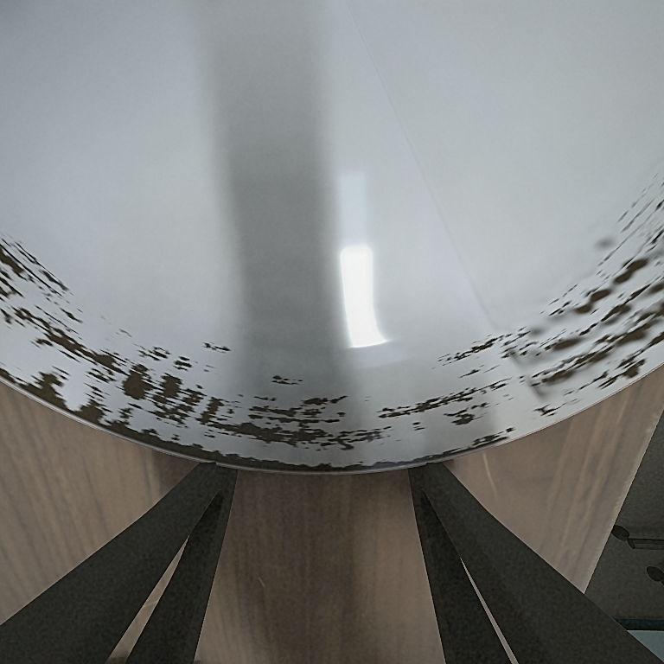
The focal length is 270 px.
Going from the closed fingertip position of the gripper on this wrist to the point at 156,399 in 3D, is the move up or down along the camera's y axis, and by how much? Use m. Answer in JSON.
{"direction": "up", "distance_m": 0.023}

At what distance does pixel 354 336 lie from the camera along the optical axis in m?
0.085

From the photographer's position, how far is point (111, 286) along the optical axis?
0.080 m

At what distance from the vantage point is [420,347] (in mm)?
85

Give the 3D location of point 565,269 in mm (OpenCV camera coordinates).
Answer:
(66, -18, 78)

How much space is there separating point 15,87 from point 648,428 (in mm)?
217

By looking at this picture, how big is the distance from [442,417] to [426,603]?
0.110 metres

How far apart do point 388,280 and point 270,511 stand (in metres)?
0.101

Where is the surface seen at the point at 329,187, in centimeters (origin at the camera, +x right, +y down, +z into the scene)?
(-0.1, -3.9, 7.4)

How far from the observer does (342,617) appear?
0.129 m

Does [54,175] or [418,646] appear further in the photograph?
[418,646]

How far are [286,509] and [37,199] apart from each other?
0.424ft

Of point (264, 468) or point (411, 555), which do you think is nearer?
point (264, 468)

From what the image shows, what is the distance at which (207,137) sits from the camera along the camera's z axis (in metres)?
0.071

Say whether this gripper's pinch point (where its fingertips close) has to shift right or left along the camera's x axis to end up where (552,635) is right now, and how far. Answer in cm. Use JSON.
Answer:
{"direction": "right", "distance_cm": 3.5}

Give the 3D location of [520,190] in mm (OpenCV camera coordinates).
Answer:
(51, -38, 74)

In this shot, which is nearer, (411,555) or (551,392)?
(551,392)

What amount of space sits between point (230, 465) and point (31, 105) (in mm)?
107

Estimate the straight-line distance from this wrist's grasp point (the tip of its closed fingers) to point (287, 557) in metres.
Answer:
0.060

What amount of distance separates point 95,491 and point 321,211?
136mm

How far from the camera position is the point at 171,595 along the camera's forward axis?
72 millimetres

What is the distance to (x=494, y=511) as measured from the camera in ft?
0.361

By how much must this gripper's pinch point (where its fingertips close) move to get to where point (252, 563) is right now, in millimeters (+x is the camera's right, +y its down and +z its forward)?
(-31, 58, 21)

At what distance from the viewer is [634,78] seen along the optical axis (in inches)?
2.63

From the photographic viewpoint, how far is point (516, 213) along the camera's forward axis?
7.6 centimetres
